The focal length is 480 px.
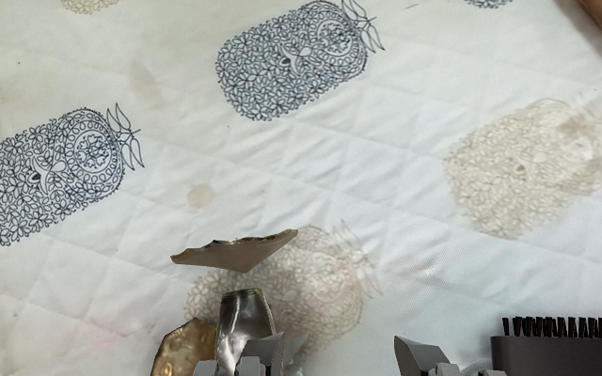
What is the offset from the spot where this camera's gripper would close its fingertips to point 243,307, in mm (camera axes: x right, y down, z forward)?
(-52, 0, 61)

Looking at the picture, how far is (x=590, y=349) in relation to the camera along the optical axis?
0.987ft

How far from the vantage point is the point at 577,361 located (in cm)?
29.8

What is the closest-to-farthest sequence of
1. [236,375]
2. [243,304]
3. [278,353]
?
[236,375] < [278,353] < [243,304]

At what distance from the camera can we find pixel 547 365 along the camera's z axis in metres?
0.297

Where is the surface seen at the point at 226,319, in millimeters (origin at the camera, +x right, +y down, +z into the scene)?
(-44, 77, 284)

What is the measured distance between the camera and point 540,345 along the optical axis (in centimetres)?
30.1

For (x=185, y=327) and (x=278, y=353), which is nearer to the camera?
(x=278, y=353)

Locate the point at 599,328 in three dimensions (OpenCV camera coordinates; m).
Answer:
(0.188, 0.089, 0.305)

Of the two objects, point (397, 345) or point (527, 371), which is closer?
point (397, 345)

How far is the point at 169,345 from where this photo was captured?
0.323m

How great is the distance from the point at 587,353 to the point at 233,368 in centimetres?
21.7

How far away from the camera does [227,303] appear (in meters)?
0.291

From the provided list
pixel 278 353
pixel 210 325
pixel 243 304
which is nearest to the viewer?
pixel 278 353

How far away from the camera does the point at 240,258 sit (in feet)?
0.971

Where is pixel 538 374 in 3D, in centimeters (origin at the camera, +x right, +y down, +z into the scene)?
(14.5, 11.4, 29.6)

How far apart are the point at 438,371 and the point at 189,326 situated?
21.9 cm

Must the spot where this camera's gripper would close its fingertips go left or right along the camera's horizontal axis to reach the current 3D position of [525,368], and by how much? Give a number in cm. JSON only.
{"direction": "right", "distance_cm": 12.0}

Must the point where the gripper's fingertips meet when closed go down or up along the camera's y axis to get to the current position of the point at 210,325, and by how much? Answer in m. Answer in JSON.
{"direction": "down", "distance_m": 0.022}

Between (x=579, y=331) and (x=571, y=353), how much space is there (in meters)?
0.016

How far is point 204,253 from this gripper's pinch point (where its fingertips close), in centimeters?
9.8

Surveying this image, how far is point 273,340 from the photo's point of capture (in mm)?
192

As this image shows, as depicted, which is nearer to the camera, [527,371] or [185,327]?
[527,371]

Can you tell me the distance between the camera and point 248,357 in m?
0.150

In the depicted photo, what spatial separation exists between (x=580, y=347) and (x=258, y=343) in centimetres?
22.5

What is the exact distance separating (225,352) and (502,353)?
0.172m
